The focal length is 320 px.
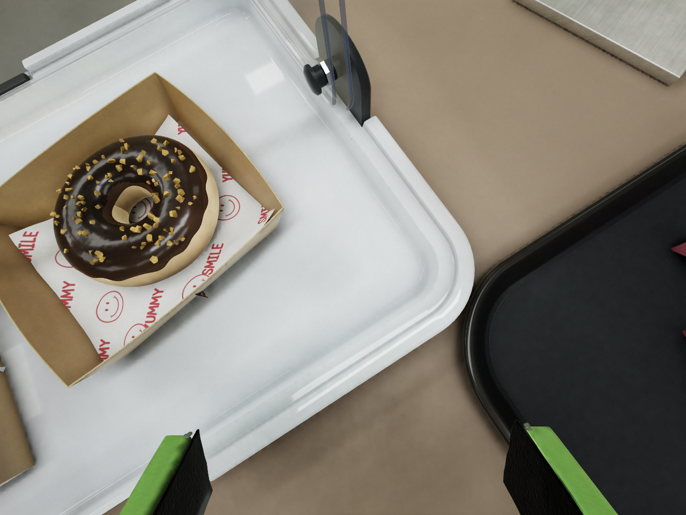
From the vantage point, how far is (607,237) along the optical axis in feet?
0.64

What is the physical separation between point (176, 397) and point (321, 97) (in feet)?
0.68

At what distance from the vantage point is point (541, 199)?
20.7 cm

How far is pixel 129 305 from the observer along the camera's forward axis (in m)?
0.19

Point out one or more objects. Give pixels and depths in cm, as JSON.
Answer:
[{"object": "chocolate donut", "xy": [101, 215], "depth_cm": 18.5}]

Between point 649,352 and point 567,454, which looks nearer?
point 567,454

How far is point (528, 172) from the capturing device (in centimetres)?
21.2

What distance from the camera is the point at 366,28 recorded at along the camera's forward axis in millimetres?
247

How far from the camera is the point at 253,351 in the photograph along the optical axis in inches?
7.58

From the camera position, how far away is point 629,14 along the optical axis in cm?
22.5

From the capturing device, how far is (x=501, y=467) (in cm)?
17.4

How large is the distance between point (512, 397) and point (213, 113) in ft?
0.87

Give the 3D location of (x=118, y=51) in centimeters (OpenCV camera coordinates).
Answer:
(-16.5, -15.2, 23.8)

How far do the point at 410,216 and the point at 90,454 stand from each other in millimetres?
229

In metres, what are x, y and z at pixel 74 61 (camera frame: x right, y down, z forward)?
(-0.192, -0.140, 0.230)

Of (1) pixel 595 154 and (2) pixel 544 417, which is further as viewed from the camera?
(1) pixel 595 154

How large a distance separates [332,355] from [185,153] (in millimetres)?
145

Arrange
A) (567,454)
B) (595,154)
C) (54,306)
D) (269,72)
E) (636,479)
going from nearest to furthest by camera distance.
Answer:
(567,454) < (636,479) < (54,306) < (595,154) < (269,72)
